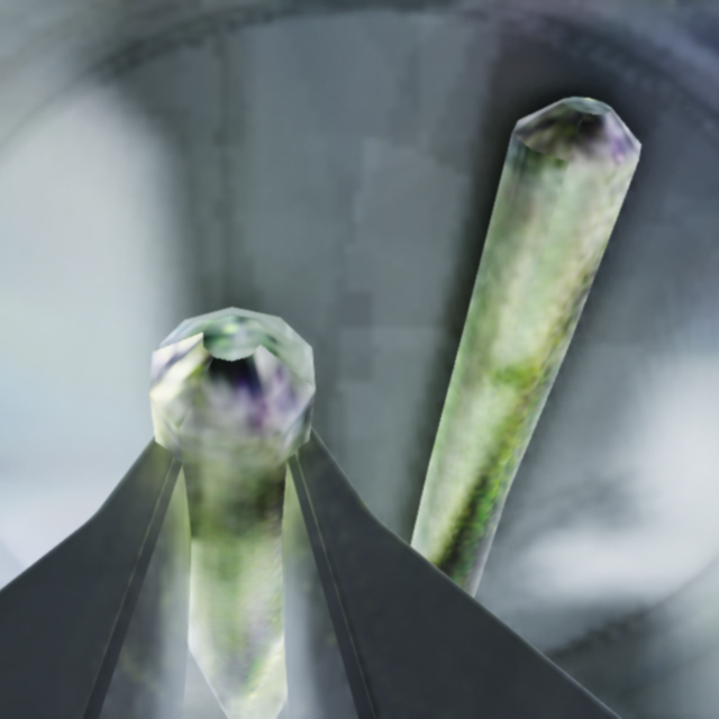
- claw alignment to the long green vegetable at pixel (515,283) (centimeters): right: 3.6, then up: 2.1
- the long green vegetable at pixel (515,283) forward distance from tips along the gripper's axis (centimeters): 1.1
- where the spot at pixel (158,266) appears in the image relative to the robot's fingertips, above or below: above
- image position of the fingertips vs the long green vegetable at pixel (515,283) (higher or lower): lower
